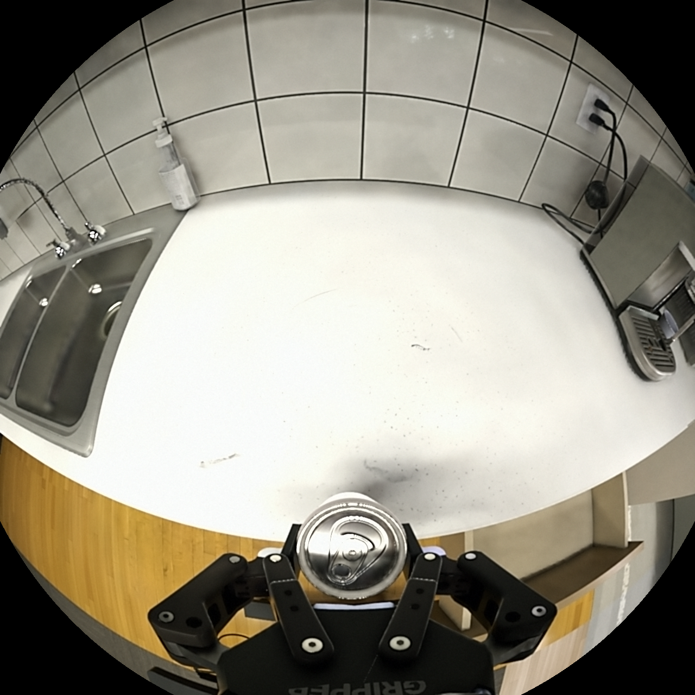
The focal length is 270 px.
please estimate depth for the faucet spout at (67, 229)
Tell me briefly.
The faucet spout at (67, 229) appears at a camera distance of 389mm.
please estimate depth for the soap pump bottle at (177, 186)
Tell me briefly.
The soap pump bottle at (177, 186) appears at a camera distance of 411mm.
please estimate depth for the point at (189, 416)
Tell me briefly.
The point at (189, 416) appears at a camera distance of 266mm.
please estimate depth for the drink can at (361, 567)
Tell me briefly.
The drink can at (361, 567) appears at a camera distance of 100mm.
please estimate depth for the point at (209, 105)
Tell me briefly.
The point at (209, 105) appears at a camera distance of 313mm.
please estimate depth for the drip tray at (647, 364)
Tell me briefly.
The drip tray at (647, 364) appears at a camera distance of 250mm.
